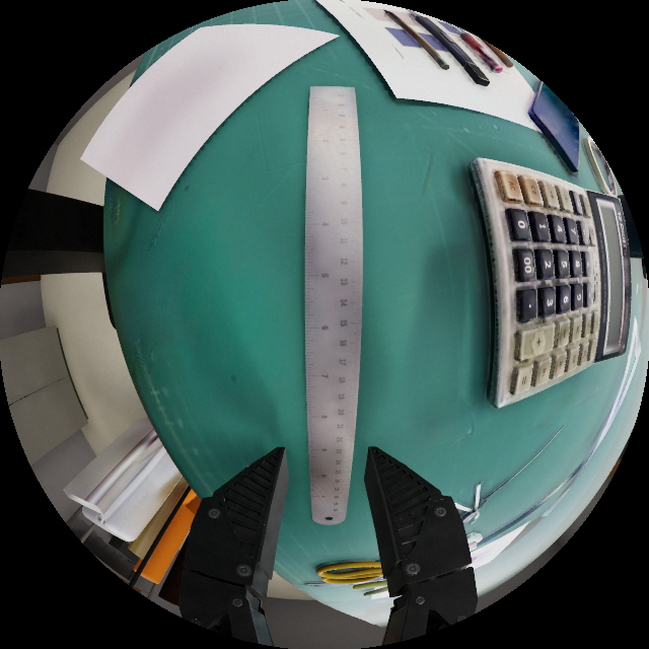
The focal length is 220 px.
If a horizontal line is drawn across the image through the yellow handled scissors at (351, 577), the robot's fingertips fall above it.
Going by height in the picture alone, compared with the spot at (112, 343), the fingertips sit lower.
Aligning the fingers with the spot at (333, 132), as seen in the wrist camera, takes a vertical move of 18 cm up.
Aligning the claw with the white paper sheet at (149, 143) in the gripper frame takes 13 cm to the left and 21 cm up.
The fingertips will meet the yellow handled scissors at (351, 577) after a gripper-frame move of 4 cm to the right, 27 cm down and 1 cm forward.
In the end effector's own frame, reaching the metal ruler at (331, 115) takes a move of 0 cm to the right, 20 cm up and 1 cm forward.
